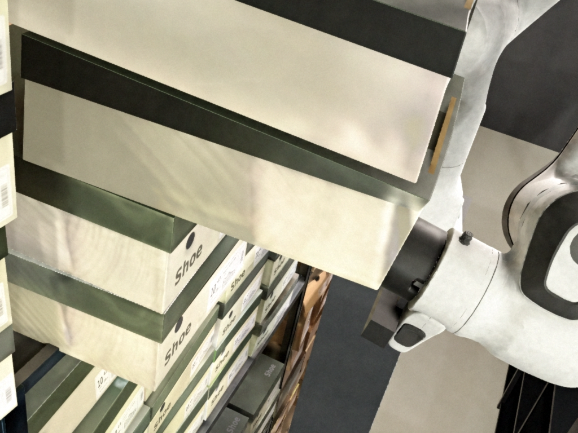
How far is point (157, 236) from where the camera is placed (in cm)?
58.4

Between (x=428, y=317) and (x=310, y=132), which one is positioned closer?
(x=310, y=132)

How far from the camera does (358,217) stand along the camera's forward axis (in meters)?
0.503

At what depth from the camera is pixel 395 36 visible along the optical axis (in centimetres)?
41.9

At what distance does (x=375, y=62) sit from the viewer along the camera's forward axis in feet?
1.423

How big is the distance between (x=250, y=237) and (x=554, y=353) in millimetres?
282

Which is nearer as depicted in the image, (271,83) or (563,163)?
(271,83)

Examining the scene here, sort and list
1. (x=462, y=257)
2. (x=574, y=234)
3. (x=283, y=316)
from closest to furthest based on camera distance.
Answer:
(x=574, y=234)
(x=462, y=257)
(x=283, y=316)

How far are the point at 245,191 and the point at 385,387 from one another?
701 mm

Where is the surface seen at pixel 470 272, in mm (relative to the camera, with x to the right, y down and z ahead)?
(159, 49, 588)

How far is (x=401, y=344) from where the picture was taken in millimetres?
649

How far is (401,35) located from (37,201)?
380 millimetres

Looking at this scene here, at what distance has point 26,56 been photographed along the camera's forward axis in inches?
20.98

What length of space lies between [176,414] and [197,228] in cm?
75.4

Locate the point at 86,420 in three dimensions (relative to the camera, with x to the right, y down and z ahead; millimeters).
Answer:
(-276, 279, 917)

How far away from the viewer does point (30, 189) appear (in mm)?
617

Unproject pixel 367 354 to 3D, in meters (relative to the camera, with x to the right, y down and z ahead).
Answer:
(0.130, 0.227, 1.106)

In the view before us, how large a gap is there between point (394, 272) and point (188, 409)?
0.887 meters

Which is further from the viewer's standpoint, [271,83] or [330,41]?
[271,83]

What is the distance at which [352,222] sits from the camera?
1.664ft

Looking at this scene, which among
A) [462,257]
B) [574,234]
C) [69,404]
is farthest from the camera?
[69,404]

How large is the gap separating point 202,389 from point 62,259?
827 millimetres

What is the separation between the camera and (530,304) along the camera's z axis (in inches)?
22.90
